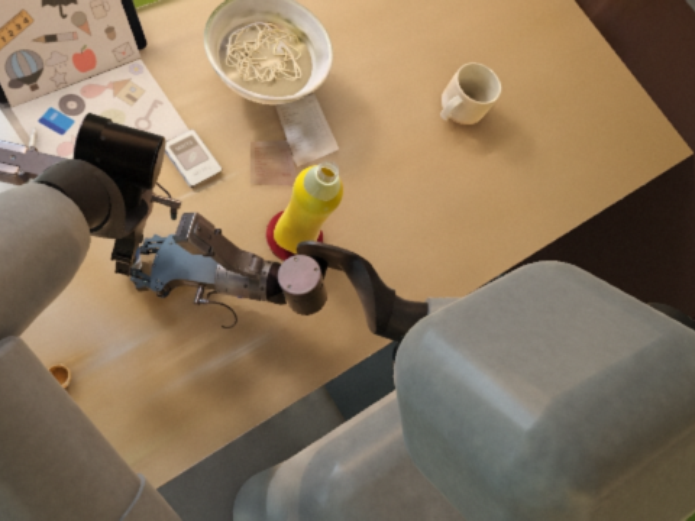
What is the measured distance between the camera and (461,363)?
0.347 meters

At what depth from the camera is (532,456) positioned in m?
0.304

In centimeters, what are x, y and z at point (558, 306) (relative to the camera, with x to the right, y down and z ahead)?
(11.5, 2.5, 37.1)

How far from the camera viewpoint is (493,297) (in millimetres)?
384

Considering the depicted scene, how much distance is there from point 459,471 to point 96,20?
954 millimetres

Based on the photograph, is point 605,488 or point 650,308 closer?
point 605,488

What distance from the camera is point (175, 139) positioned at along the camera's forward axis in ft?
3.461

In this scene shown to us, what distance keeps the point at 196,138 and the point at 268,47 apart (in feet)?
0.641

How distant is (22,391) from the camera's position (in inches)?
15.18

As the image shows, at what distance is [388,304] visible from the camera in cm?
89.0

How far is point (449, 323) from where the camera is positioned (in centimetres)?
36.9

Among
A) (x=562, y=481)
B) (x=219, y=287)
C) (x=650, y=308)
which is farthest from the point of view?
(x=219, y=287)

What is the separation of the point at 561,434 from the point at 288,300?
623 mm

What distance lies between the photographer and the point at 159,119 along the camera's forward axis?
3.505 ft

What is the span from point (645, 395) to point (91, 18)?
992 mm

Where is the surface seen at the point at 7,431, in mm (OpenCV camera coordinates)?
(-192, 97, 374)

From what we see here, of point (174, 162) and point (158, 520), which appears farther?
point (174, 162)
